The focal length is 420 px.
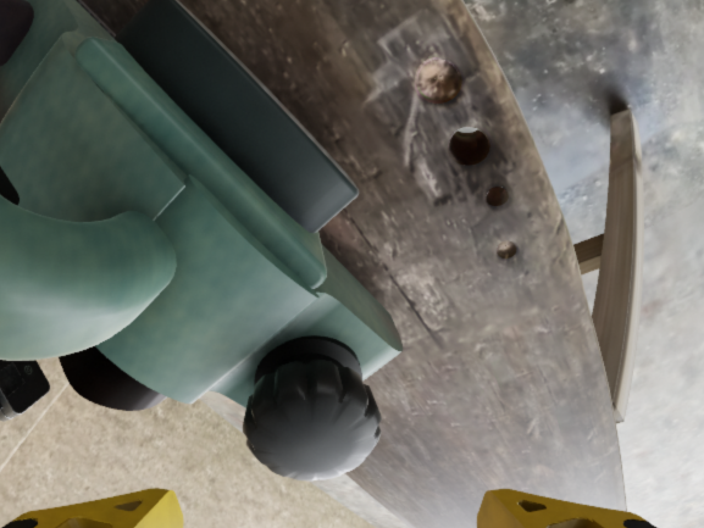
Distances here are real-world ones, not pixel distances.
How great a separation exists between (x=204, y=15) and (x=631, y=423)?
63.49 inches

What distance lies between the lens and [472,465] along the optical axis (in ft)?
1.142

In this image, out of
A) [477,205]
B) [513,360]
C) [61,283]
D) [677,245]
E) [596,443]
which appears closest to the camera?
[61,283]

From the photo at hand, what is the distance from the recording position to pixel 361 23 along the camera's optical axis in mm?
173

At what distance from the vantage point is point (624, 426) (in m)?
1.195

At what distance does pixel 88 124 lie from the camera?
0.118 meters

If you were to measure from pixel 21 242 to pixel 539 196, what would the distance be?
214mm

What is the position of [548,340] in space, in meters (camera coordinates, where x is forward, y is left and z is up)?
(0.249, -0.127, -0.049)

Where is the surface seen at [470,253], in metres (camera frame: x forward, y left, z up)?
(0.228, -0.066, 0.006)

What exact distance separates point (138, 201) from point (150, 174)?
1.0 centimetres

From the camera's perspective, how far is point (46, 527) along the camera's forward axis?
0.055 metres

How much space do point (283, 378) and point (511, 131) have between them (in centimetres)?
15.3

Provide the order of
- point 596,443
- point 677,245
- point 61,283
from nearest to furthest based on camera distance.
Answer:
point 61,283 < point 596,443 < point 677,245

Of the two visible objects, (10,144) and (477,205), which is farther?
(477,205)

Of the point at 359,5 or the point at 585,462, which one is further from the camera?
the point at 585,462

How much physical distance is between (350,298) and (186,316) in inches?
3.20

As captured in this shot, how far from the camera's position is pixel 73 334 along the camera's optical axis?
0.290 feet

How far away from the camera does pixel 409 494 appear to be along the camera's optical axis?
0.409 m

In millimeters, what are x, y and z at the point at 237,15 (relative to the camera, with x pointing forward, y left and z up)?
(181, 57, 126)

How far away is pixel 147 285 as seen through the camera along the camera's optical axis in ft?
0.359

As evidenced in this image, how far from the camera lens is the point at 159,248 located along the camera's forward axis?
0.394ft

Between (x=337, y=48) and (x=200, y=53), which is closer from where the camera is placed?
(x=200, y=53)

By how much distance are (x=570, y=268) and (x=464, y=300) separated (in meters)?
0.067
